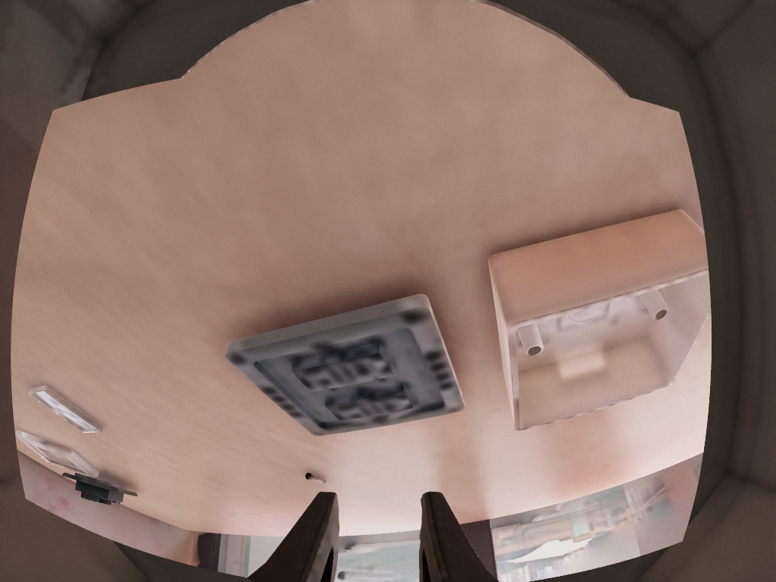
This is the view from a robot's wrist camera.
<question>The gripper needs to line up with the white switch rocker; what side-to-side move does that take?</question>
<answer>left: 252 mm</answer>
<question>Along the gripper's pointing direction, how far is the fingertip plane from the grey switch module at pixel <358, 374>?</question>
<answer>62 mm</answer>
<question>Still short of the white switch rocker after the jaws advance 200 mm straight ahead? Yes or no?</question>
<answer>no</answer>
<question>Check the distance from my fingertips to the empty white back box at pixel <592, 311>.</question>
<answer>122 mm</answer>
<question>Work out how far the gripper fingertips are from the spot at pixel <363, 344>.</question>
<answer>64 mm</answer>
<question>Relative to the gripper's current aim, how far over and up or down is the grey switch module at pixel <358, 374>?</question>
<answer>left: 10 mm, up: 4 mm</answer>
<question>How far should you strafe to line up with the spot at pixel <293, 351>?</question>
<answer>left: 34 mm</answer>
<question>wrist camera vertical offset from the gripper's centerline to the spot at pixel <293, 351></question>
<answer>up: 17 mm</answer>
